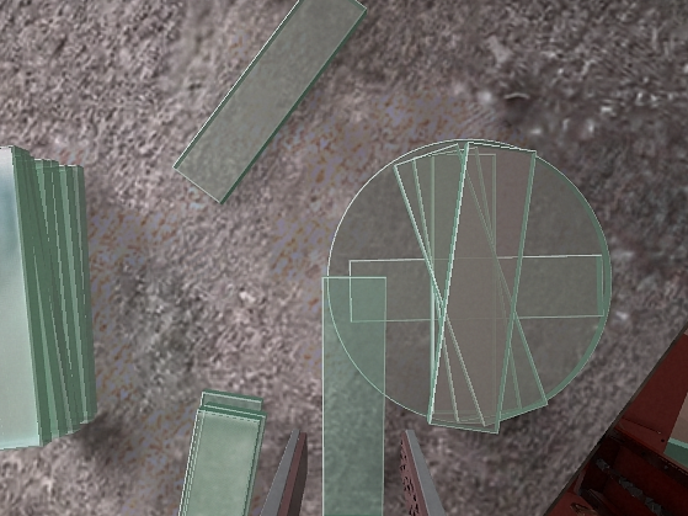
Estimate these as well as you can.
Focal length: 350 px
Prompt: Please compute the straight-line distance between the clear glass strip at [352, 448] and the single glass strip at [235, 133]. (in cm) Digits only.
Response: 16.4

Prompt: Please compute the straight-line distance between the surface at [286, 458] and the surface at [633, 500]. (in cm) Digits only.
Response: 72.2

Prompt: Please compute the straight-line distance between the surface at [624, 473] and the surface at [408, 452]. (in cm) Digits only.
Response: 70.3

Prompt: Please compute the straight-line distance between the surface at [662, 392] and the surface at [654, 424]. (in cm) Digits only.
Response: 6.5

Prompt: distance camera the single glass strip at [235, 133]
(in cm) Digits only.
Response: 17.6

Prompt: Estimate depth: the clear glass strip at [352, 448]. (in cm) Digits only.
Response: 16.6

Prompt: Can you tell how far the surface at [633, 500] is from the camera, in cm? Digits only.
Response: 55.0

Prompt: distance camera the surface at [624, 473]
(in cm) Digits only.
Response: 58.2

